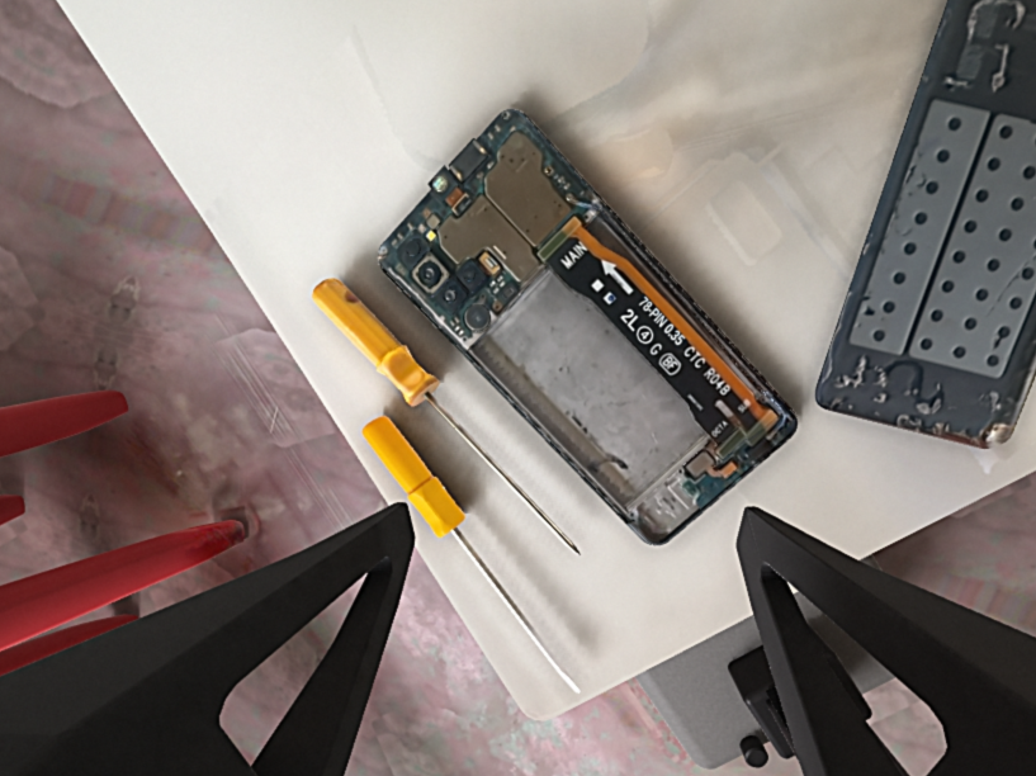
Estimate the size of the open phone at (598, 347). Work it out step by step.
True size ≈ 15.5 cm
Edges: (436, 173), (730, 489)
Size in pixels = √((730 − 436)² + (489 − 173)²) = 432 px
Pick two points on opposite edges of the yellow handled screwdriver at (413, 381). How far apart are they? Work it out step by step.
True size ≈ 13.7 cm
Edges: (319, 283), (580, 555)
Size in pixels = √((580 − 319)² + (555 − 283)²) = 377 px
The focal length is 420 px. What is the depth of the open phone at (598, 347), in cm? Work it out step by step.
Distance = focal length × true size / size in pixels = 420 × 15.5 / 432 = 15.1 cm
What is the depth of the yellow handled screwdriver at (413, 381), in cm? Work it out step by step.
Distance = focal length × true size / size in pixels = 420 × 13.7 / 377 = 15.3 cm
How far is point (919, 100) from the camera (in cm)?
14.0
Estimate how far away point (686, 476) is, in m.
0.158
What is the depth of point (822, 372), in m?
0.152
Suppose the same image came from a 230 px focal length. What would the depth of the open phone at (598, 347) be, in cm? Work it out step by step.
Distance = focal length × true size / size in pixels = 230 × 15.5 / 432 = 8.3 cm
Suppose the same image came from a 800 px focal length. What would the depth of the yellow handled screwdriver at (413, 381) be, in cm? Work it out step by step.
Distance = focal length × true size / size in pixels = 800 × 13.7 / 377 = 29.1 cm
